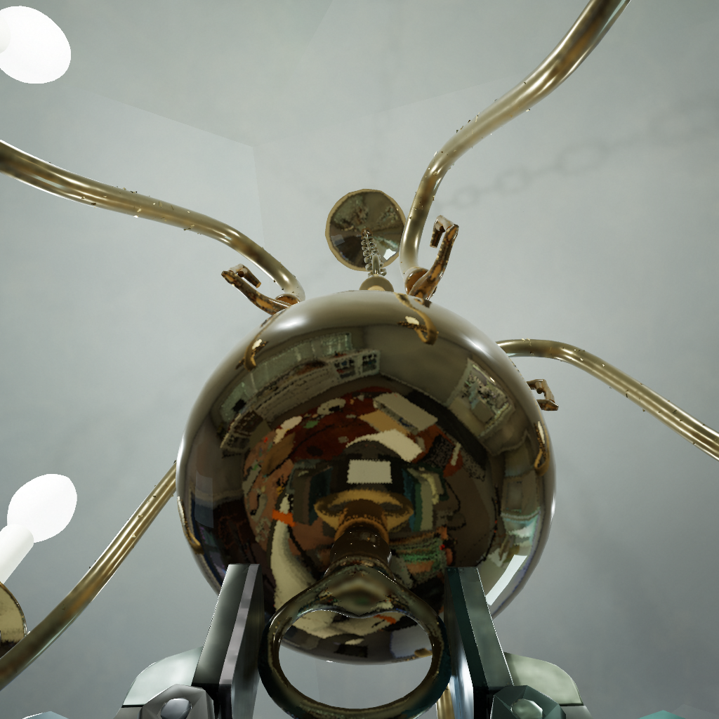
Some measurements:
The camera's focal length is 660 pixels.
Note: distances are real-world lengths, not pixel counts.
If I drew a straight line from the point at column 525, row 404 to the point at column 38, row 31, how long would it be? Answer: Approx. 353 millimeters.
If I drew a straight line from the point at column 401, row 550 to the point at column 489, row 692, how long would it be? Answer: Approx. 65 millimeters.
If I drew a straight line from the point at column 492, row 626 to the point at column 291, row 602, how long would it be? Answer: Approx. 48 millimeters.
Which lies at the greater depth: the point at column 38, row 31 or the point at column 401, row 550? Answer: The point at column 38, row 31.
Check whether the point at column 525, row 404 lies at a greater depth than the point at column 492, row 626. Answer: Yes.
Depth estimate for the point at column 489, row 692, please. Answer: Approx. 111 millimeters.
